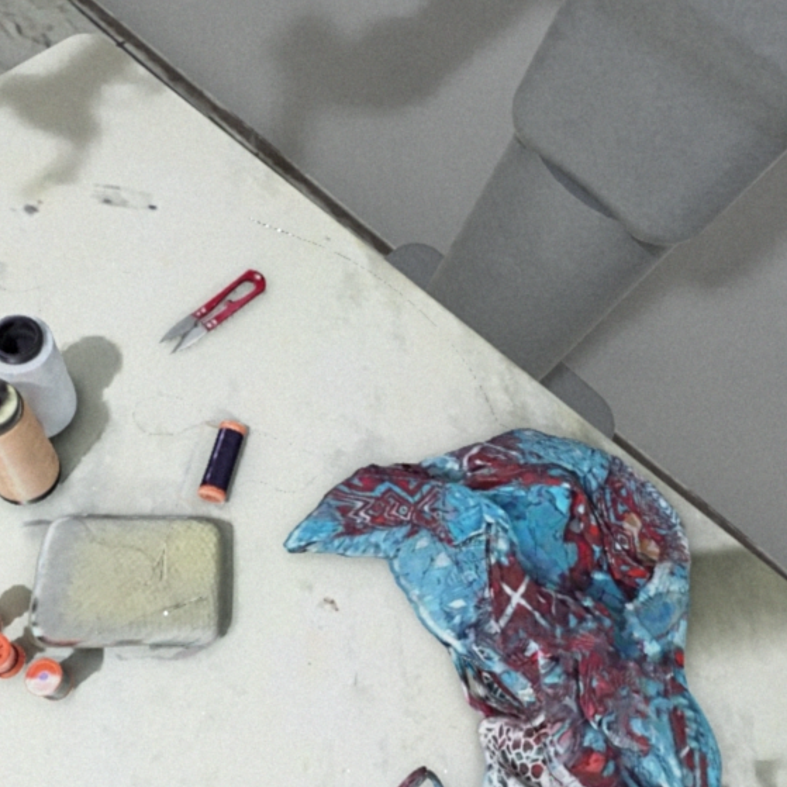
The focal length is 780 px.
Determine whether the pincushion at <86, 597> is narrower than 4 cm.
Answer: Nope
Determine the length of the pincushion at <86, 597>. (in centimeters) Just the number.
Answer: 11.7
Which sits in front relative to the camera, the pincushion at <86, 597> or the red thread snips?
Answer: pincushion
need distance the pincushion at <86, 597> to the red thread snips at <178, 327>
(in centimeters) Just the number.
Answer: 21.7
